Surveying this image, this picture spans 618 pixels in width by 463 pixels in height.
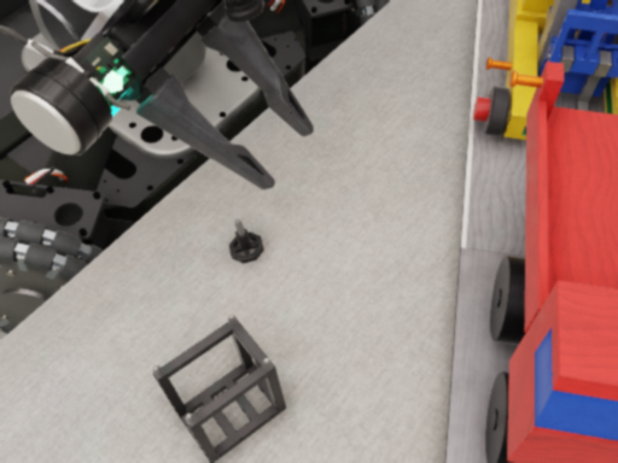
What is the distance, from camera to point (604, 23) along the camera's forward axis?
1.290 ft

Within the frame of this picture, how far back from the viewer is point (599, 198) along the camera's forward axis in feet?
1.045

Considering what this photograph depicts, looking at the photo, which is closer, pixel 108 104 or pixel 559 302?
pixel 559 302

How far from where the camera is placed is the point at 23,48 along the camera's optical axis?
836 millimetres

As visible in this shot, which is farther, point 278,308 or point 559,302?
point 278,308

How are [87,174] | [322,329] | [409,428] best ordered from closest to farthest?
1. [409,428]
2. [322,329]
3. [87,174]

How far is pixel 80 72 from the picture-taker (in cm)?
30.9

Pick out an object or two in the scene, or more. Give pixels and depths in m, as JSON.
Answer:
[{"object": "steering wheel", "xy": [245, 242], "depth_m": 0.413}]

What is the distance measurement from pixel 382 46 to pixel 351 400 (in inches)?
11.55

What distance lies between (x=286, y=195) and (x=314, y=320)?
9.4 centimetres

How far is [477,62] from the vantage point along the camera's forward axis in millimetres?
483

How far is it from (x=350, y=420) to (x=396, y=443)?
1.00 inches

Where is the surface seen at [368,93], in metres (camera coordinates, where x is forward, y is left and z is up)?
(0.501, -0.043, 0.099)

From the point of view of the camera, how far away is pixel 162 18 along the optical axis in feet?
1.104

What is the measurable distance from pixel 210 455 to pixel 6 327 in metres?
0.501

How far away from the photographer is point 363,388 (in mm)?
364

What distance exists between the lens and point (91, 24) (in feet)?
1.091

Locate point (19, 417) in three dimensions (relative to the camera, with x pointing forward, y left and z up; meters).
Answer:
(0.373, 0.154, -0.099)
